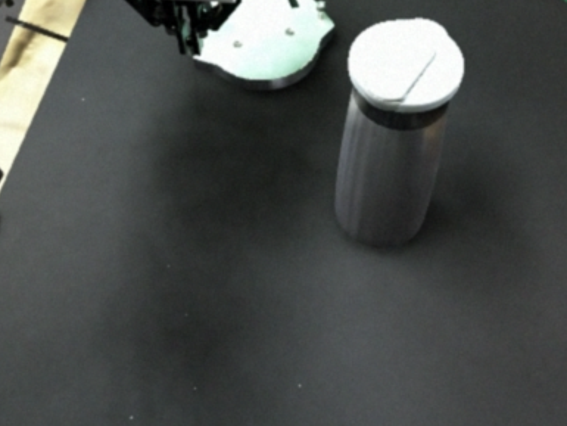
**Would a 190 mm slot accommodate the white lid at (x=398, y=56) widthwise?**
yes

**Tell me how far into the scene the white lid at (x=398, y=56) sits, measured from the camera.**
Roughly 455 mm from the viewpoint.

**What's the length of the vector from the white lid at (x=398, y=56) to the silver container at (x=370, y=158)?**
95 mm or so.

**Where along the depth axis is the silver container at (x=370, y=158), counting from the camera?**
That's 505 mm.

